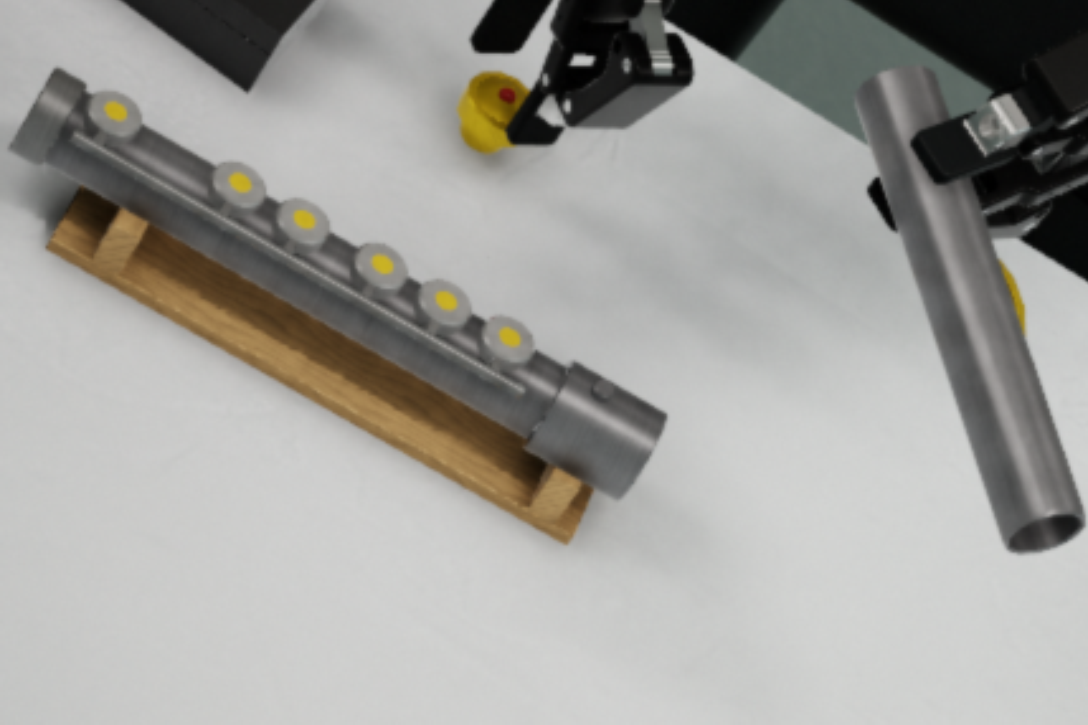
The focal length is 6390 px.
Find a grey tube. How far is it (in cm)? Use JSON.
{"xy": [982, 356], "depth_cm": 231.0}
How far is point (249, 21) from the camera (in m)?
2.507
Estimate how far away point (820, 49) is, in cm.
389.5
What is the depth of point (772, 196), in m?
2.629
